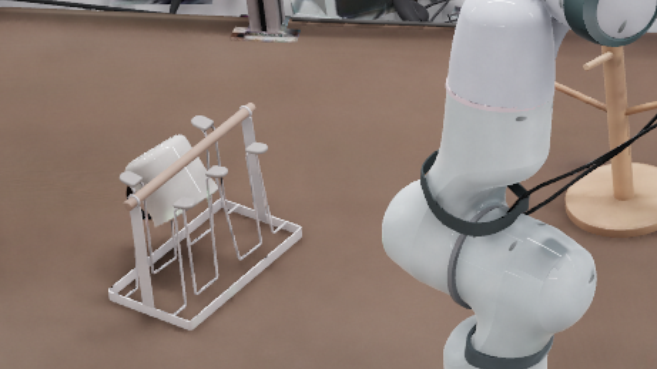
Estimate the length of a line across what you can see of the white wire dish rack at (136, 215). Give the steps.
Actual span: about 24.3 cm
Edge pixels: (108, 290), (260, 170)
Span in the image = sqrt((260 - 108)^2 + (290 - 170)^2) = 194 px
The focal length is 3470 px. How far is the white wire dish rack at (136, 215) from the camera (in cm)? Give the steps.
Distance from the camera = focal length * actual span / span in the image = 3470 * 24.3 / 194 = 434.6 cm
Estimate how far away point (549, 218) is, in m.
4.308
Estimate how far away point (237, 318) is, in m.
4.187
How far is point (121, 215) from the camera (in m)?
4.387
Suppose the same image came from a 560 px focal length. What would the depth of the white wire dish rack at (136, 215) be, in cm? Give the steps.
Distance from the camera = focal length * actual span / span in the image = 560 * 24.3 / 194 = 70.1 cm
